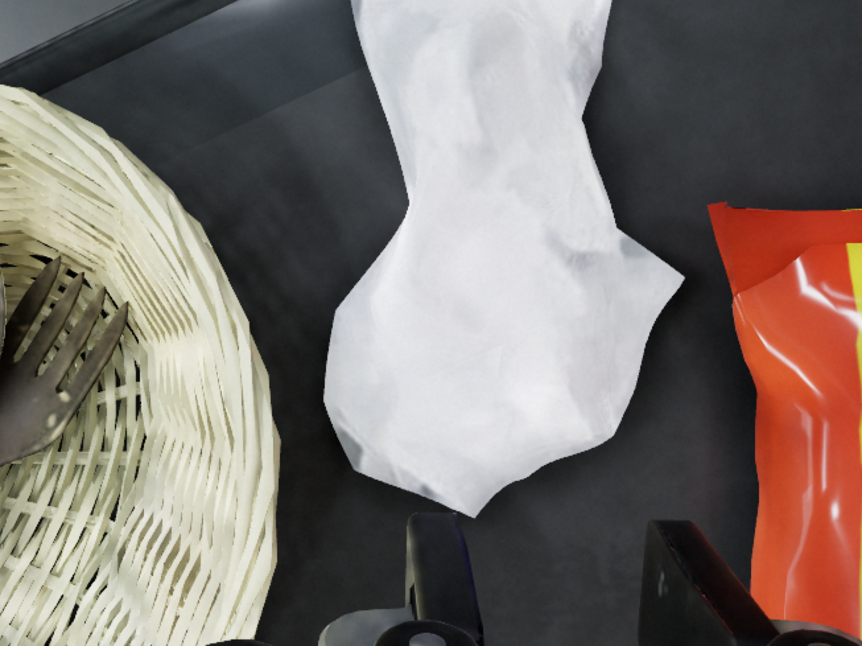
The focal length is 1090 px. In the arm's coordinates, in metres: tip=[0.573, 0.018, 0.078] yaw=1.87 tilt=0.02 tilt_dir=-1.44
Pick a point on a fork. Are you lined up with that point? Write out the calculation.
Fork: pixel (37, 416)
Where the gripper would land: (496, 429)
Gap right in the picture: about -0.105 m
Gap up in the picture: about -0.007 m
Picture right, in the arm's axes = (cos(yaw), sin(yaw)) = (cos(1.87), sin(1.87)) = (-0.295, 0.956)
Picture up, in the arm's axes = (-sin(yaw), cos(yaw)) = (-0.956, -0.295)
Move = gap right * picture right + gap up * picture up = -0.105 * (-0.295, 0.956) + (-0.007) * (-0.956, -0.295) = (0.038, -0.098) m
New position = tip + move = (0.573, 0.018) + (0.038, -0.098) = (0.611, -0.080) m
Length of the move = sqrt(0.038^2 + (-0.098)^2) = 0.105 m
Lined up (within 0.02 m)? 0.105 >= 0.02, so no
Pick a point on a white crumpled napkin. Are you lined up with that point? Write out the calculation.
White crumpled napkin: pixel (551, 350)
Where the gripper would land: (496, 429)
Gap right in the picture: about 0.011 m
Gap up in the picture: about 0.016 m
Picture right, in the arm's axes = (cos(yaw), sin(yaw)) = (cos(1.87), sin(1.87)) = (-0.295, 0.956)
Picture up, in the arm's axes = (-sin(yaw), cos(yaw)) = (-0.956, -0.295)
Move = gap right * picture right + gap up * picture up = 0.011 * (-0.295, 0.956) + 0.016 * (-0.956, -0.295) = (-0.019, 0.006) m
New position = tip + move = (0.573, 0.018) + (-0.019, 0.006) = (0.554, 0.024) m
Length of the move = sqrt((-0.019)^2 + 0.006^2) = 0.01992 m
Lined up (within 0.02 m)? 0.01992 < 0.02, so yes
